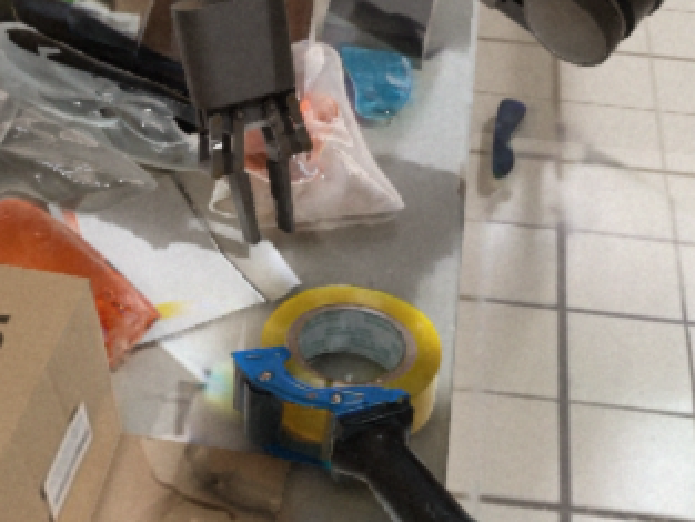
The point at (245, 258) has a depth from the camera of 1.036 m.
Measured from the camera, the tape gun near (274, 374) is 0.863 m away.
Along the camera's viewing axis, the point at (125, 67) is 1.135 m out.
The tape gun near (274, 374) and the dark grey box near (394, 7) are 0.554 m apart.
